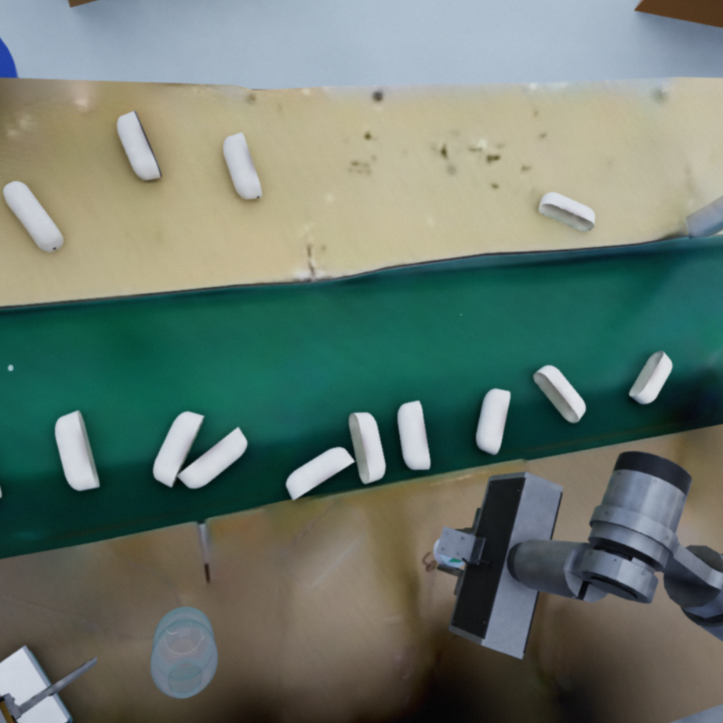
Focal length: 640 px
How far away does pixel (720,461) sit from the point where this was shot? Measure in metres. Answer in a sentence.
Looking through the camera, pixel (720,461) is about 1.174 meters away.
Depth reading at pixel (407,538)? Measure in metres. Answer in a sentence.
By my estimate, pixel (407,538) is 0.985 meters from the camera.
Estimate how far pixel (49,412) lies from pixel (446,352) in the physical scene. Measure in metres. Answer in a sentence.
The Euclidean distance from pixel (446,352) to pixel (49,412) measures 0.624 meters.
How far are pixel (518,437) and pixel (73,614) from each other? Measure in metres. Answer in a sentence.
The direct distance between pixel (518,437) and pixel (73,614) works out to 0.725 meters.
